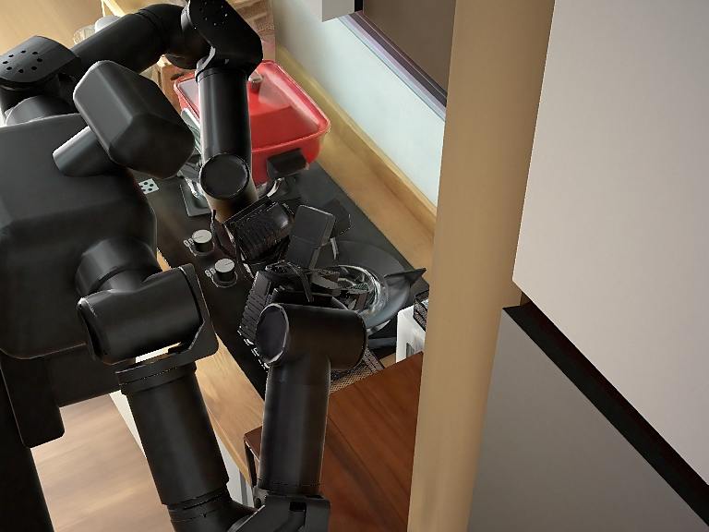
What distance is there between the red pot lid @ (288, 113) and point (31, 160)? Round it.

3 ft

quick check: point (282, 474) or the red pot lid @ (288, 113) closer to cam?

point (282, 474)

the depth at point (393, 365)? Round it.

6 ft

Estimate the distance that separates point (282, 474) and point (84, 125). Round it.

2 ft

Of the two, point (84, 125) and point (285, 134), which one is farther back?

point (285, 134)

Checking: how far is the stove fixture @ (394, 284) from my camera right now? Round it.

7 ft

